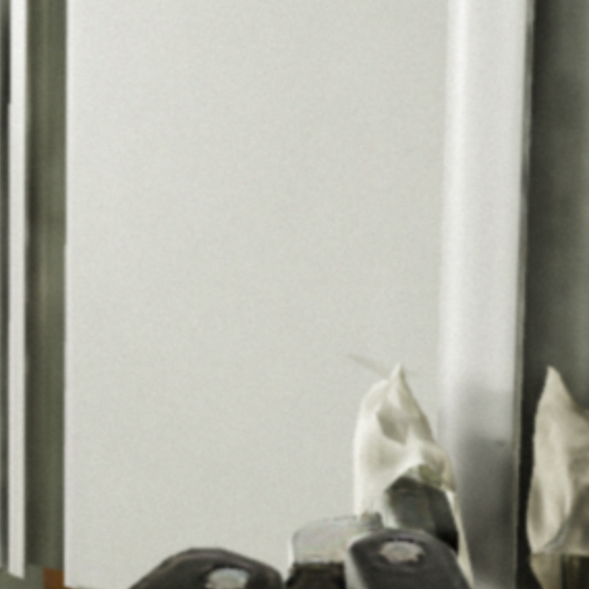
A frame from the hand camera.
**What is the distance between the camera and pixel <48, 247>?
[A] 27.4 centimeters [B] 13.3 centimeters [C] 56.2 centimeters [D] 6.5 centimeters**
C

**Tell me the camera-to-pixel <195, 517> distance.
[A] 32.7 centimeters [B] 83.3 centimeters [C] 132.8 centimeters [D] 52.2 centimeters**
D

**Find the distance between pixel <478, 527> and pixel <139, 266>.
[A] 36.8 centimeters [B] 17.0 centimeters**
A

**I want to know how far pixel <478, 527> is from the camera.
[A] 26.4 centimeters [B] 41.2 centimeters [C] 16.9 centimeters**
C

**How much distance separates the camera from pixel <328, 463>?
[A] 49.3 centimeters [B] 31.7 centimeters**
A

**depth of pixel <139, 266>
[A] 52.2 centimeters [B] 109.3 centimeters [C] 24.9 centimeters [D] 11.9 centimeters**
A

